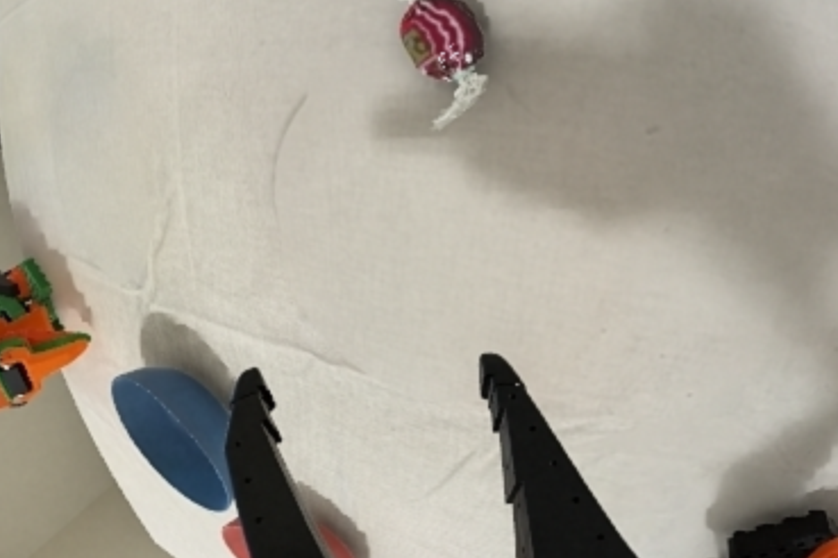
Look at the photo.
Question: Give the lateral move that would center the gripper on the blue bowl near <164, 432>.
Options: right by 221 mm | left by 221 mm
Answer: left by 221 mm

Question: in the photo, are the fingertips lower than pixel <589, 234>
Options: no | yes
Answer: yes

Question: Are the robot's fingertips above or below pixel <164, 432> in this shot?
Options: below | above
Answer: above

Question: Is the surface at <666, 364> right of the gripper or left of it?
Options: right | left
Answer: right

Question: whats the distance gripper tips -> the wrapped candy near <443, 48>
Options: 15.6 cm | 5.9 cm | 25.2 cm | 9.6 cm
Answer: 9.6 cm

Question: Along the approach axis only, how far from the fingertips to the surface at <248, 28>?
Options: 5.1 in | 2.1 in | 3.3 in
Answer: 5.1 in

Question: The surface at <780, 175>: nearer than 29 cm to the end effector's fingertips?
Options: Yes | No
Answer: Yes

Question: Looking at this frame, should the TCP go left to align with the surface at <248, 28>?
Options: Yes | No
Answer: Yes

